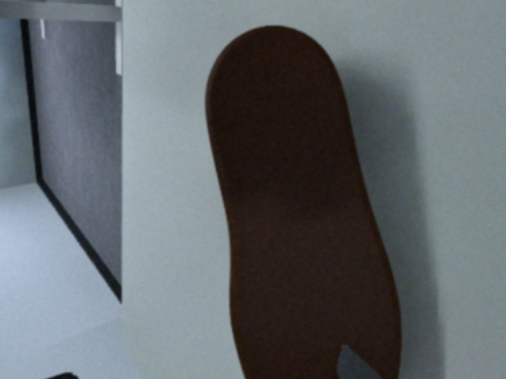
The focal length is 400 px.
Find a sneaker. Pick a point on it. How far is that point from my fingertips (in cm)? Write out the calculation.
Where the fingertips would meet: at (205, 368), depth ~ 11.7 cm
Sneaker: at (262, 91), depth ~ 19.4 cm
Forward = object depth - fingertip depth = 19.4 - 11.7 = 7.7 cm
Right of the fingertips ~ 2.9 cm
Down from the fingertips ~ -9.9 cm
Total distance = sqrt(forward**2 + right**2 + down**2) = sqrt(7.7**2 + 2.9**2 + (-9.9)**2) = 12.9 cm
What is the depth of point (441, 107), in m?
0.184
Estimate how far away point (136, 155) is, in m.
0.462
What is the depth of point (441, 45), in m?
0.179
